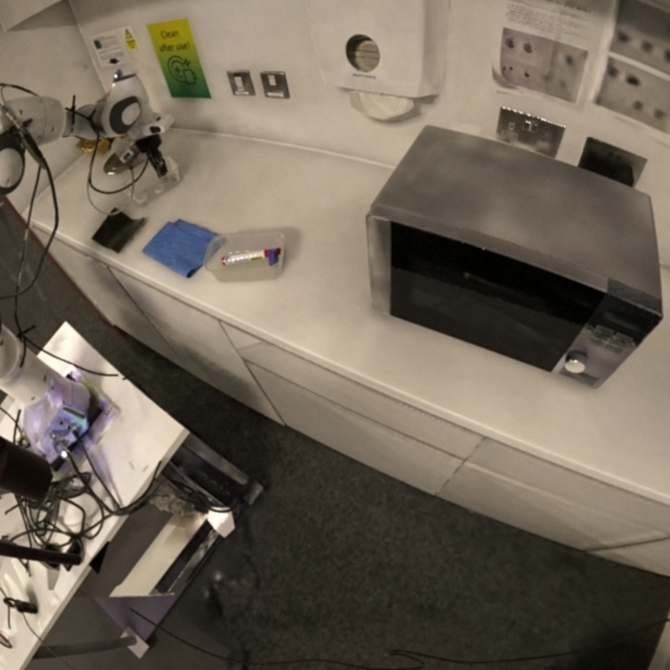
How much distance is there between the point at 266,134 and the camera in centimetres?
111.6

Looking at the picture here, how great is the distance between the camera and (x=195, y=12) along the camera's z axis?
812 millimetres

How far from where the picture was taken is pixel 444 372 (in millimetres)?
687

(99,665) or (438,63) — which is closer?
(438,63)

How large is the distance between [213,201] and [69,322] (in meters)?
1.644

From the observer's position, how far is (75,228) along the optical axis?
104.3 cm

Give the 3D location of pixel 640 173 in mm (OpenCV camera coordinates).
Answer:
(647, -338, 631)

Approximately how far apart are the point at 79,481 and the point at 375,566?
1021 mm

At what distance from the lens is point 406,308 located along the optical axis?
0.699 metres

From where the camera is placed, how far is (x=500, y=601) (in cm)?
114.9

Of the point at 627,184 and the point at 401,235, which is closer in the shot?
the point at 401,235

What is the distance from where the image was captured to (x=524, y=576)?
3.884 feet

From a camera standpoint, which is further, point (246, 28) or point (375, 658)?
point (375, 658)

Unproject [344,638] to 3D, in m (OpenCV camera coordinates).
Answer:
(0.025, 1.080, 1.150)

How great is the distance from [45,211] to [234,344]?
3.063 ft

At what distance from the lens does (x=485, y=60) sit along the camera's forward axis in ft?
2.088

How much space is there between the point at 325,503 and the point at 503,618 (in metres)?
0.810
